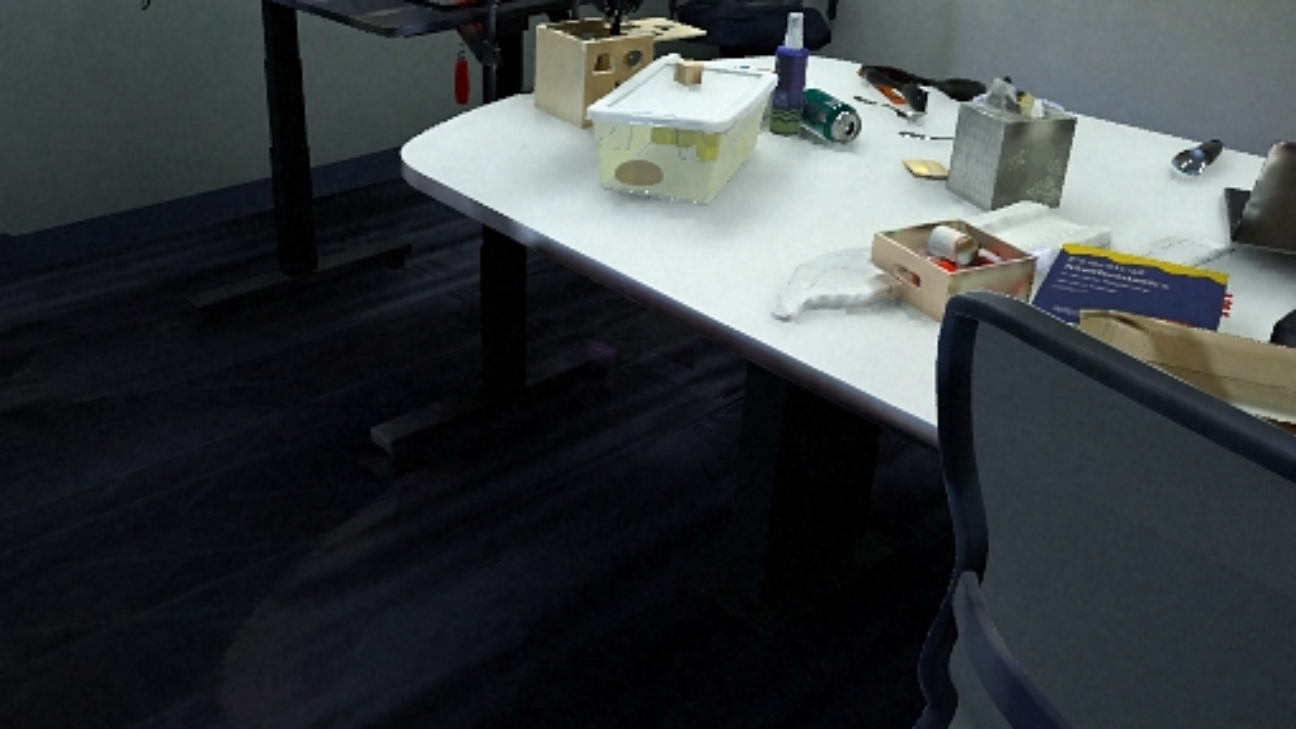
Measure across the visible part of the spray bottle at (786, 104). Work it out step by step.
Actual size ~ 14.3 cm
Opposite edges: (783, 137), (792, 48)
Apparent size = sqrt((792 - 783)**2 + (137 - 48)**2) = 89 px
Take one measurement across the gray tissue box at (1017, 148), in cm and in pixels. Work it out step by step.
Actual size ~ 15.4 cm
Opposite edges: (955, 136), (1069, 159)
Apparent size = sqrt((1069 - 955)**2 + (159 - 136)**2) = 116 px
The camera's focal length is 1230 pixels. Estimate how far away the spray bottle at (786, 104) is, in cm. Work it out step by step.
Depth = focal length * actual size / apparent size = 1230 * 14.3 / 89 = 197.6 cm
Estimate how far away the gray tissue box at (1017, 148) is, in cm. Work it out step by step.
Depth = focal length * actual size / apparent size = 1230 * 15.4 / 116 = 163.3 cm
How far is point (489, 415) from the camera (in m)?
2.622
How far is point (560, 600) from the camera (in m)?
2.074
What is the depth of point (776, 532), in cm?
201.3
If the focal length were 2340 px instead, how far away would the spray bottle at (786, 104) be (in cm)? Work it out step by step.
Depth = focal length * actual size / apparent size = 2340 * 14.3 / 89 = 376.0 cm
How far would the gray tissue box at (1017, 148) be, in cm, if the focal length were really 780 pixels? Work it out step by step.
Depth = focal length * actual size / apparent size = 780 * 15.4 / 116 = 103.6 cm
